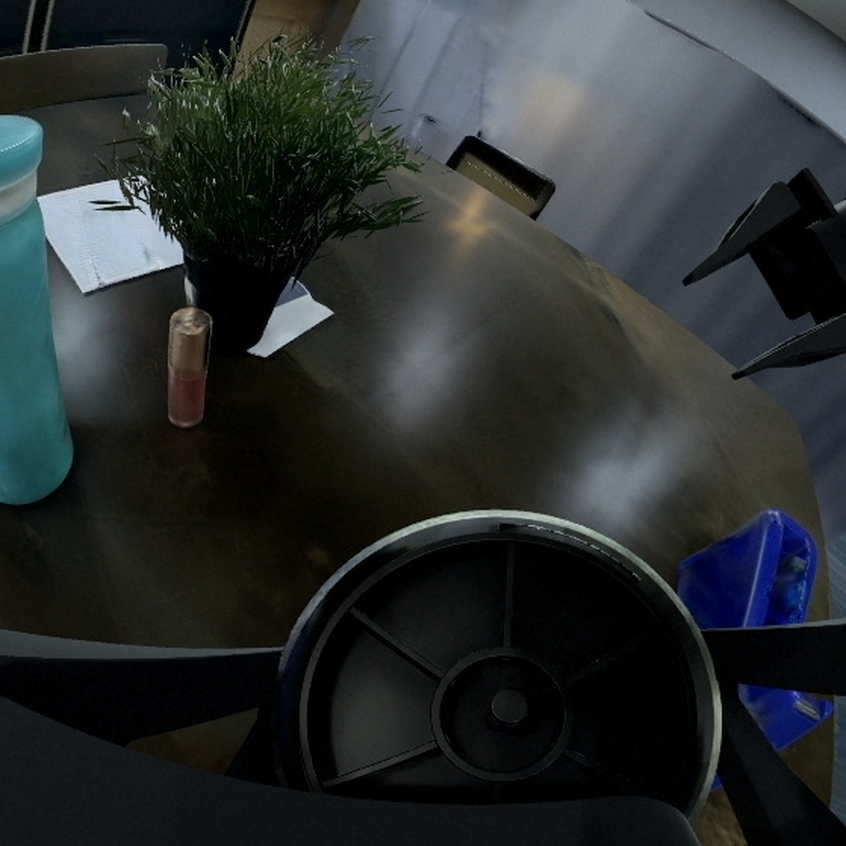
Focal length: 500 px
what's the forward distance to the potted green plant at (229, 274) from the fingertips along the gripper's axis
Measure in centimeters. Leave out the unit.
19.8
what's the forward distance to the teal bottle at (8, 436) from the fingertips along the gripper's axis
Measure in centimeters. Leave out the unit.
7.5
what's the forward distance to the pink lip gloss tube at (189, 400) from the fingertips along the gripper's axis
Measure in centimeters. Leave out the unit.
18.5
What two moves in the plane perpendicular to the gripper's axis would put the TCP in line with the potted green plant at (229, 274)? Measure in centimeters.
16.7 left / 15.3 up
